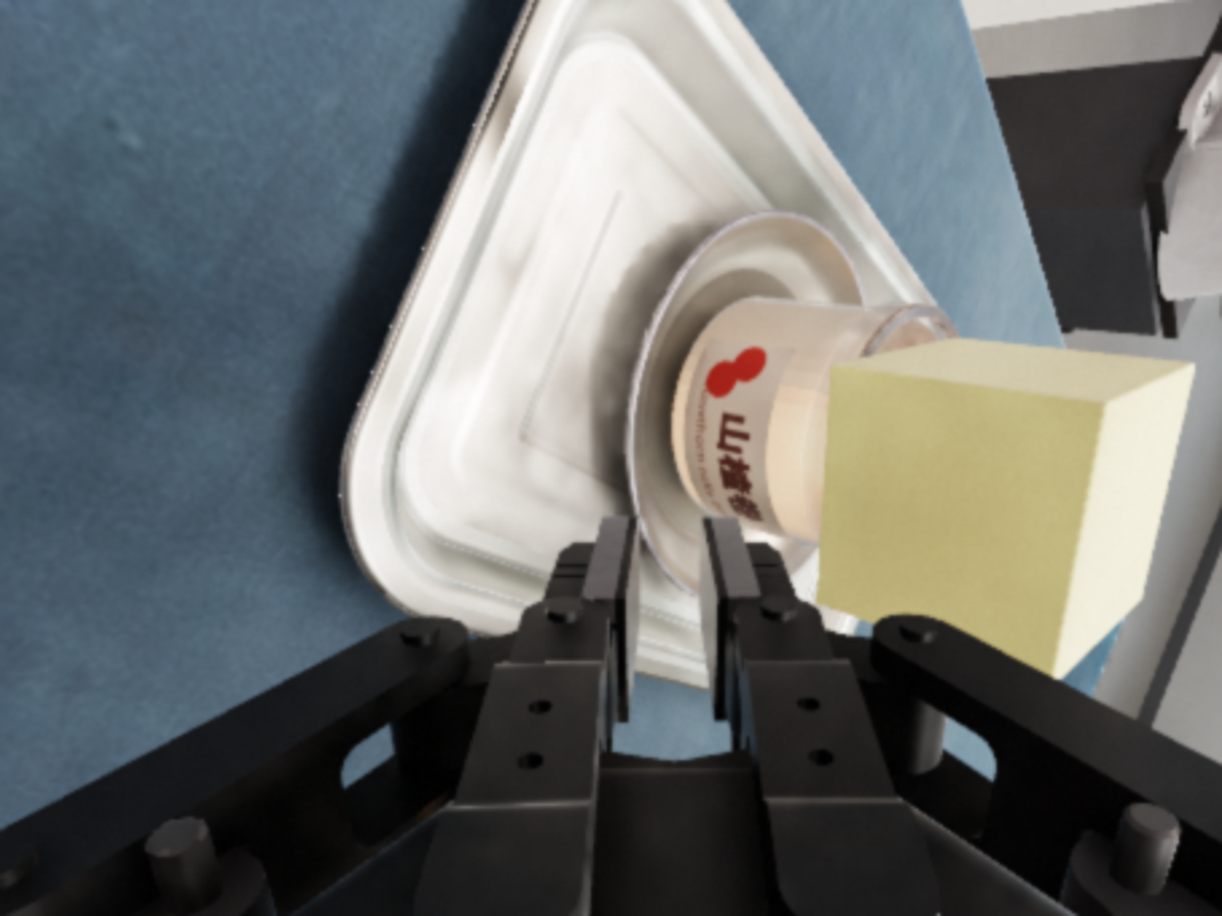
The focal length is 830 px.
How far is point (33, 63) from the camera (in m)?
0.144
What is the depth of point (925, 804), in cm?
11.0
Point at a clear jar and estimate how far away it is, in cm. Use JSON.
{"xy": [723, 406], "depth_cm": 25.6}
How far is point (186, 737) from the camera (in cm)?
8.9
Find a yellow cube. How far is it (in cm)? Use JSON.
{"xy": [995, 474], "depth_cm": 19.7}
